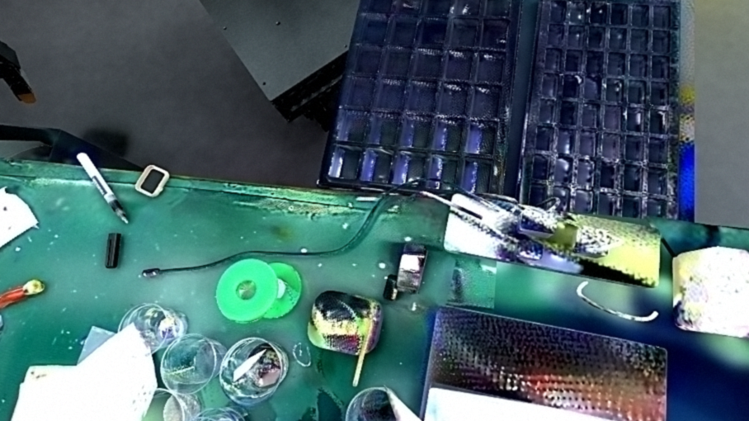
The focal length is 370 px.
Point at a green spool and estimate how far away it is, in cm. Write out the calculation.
Position in the image: (280, 285)
Endpoints: (216, 290), (300, 290)
Size in pixels = 300 - 216 = 84 px
Physical size ~ 10.7 cm
Depth = focal length * physical size / size in pixels = 370 * 10.7 / 84 = 47.1 cm
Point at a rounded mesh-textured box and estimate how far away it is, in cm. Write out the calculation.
Position in the image: (333, 316)
Endpoints: (307, 328), (376, 345)
Size in pixels = sqrt((376 - 307)**2 + (345 - 328)**2) = 71 px
Physical size ~ 9.3 cm
Depth = focal length * physical size / size in pixels = 370 * 9.3 / 71 = 48.5 cm
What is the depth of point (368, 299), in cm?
49.8
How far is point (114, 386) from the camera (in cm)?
50.3
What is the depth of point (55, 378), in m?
0.517
